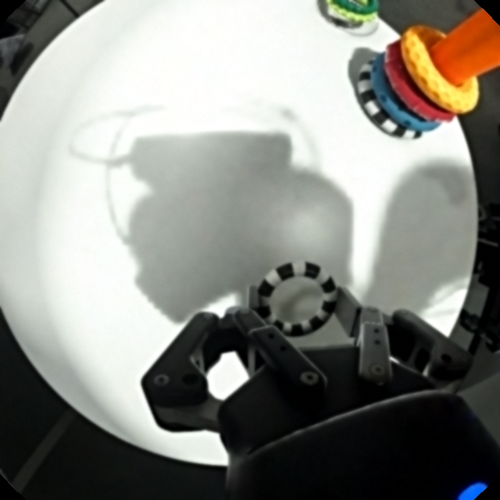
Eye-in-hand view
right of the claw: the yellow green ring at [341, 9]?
yes
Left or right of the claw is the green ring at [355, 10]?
right
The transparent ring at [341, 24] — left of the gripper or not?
no
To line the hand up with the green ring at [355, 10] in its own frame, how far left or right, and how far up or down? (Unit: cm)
right: 8.1 cm, up: 29.8 cm
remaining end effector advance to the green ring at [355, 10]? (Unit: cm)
4.3 cm
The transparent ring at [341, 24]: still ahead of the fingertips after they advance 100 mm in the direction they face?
no
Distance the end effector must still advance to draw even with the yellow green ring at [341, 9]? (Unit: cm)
5.2 cm
